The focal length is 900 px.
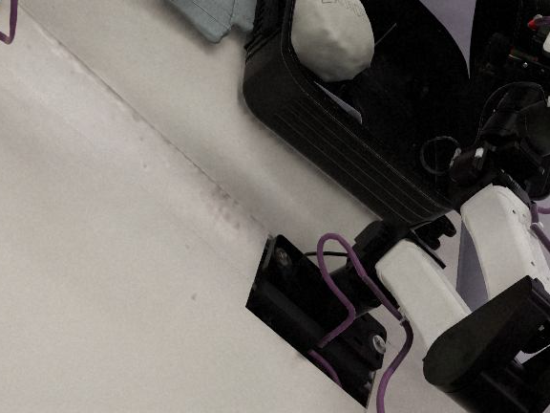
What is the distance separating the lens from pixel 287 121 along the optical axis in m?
1.18

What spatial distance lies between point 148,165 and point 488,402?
44.9cm

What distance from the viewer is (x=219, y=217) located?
105.3 cm

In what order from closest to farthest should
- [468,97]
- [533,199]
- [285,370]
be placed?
[285,370] < [533,199] < [468,97]

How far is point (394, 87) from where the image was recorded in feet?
5.03

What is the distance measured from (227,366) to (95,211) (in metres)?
0.21

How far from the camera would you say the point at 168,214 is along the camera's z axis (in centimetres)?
99.3

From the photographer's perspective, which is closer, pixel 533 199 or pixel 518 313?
pixel 518 313

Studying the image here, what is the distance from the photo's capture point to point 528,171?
38.86 inches

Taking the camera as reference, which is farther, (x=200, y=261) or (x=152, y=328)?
(x=200, y=261)

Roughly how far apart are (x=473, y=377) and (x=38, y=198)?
437mm

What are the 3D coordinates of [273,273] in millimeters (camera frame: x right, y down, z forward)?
(-2, 78, 1044)

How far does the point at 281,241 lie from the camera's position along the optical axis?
3.558ft

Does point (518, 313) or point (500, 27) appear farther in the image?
point (500, 27)

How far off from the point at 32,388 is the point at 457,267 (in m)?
0.86

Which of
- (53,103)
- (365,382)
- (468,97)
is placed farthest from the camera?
(468,97)

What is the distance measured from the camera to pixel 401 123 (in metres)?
1.47

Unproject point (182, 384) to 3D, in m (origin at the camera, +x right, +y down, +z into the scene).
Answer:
(-0.091, 0.176, 0.891)

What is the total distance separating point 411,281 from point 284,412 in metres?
0.20

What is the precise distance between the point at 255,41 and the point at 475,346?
0.60 m

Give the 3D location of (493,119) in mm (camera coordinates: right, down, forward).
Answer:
(245, -97, 1023)

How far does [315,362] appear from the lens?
1079mm

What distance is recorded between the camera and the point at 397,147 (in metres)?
1.44
